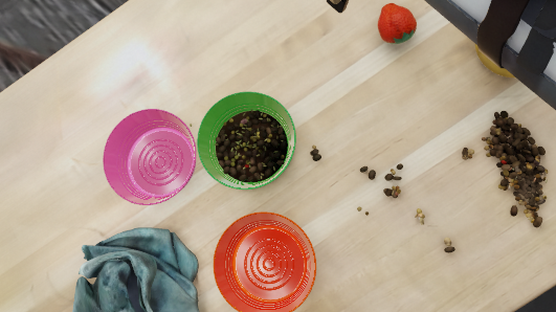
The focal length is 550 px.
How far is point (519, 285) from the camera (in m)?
0.61
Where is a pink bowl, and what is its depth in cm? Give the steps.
Pixel: (161, 170)
Opposite edges: (149, 108), (149, 204)
Span in pixels = 204 - 108 = 96 px
Real span ≈ 11.8 cm
Distance from the camera = focal length × real span / span in pixels = 550 × 11.8 / 96 = 67.6 cm
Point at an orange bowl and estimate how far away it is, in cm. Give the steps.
Pixel: (268, 282)
Opposite edges: (213, 265), (315, 265)
Span in pixels = 315 - 213 = 102 px
Real span ≈ 11.7 cm
Distance from the camera = focal length × real span / span in pixels = 550 × 11.7 / 102 = 63.1 cm
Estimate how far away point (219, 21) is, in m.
0.73
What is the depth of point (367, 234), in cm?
65.4
